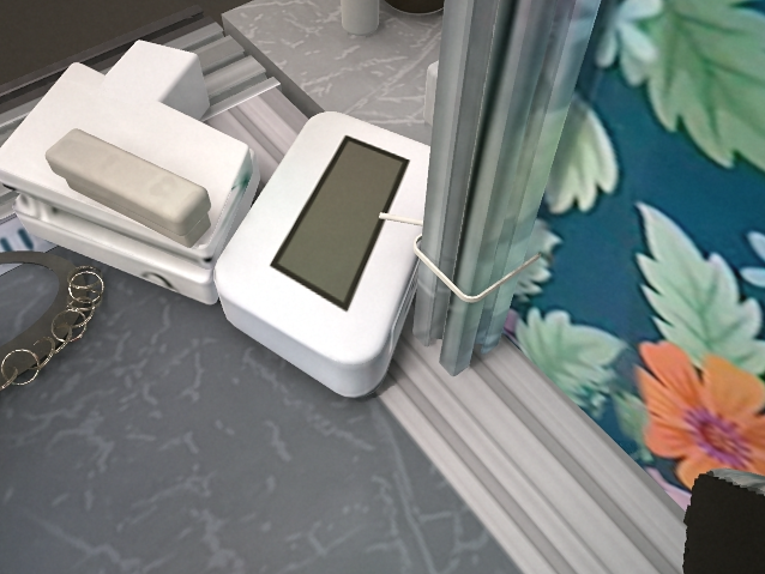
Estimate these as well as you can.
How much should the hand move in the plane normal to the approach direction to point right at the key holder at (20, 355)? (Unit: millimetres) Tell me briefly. Move 168 mm left and 80 mm down.
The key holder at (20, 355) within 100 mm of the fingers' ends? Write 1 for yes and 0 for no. 0
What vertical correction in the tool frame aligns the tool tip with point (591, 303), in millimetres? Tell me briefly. The gripper should go 37 mm down.
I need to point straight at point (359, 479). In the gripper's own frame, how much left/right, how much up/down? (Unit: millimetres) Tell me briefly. Shift 4 mm right and 124 mm down.
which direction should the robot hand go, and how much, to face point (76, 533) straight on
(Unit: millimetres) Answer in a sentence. The in-plane displacement between the gripper axis and point (76, 533) amounts to 119 mm left and 140 mm down.
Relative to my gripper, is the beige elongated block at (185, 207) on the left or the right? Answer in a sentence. Measured against the claw, the beige elongated block at (185, 207) lies left.
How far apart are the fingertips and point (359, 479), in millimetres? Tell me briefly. The distance from the fingertips to point (359, 479) is 263 mm.
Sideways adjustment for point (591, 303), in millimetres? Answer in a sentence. The left/right displacement of point (591, 303) relative to the tool tip is 102 mm right.
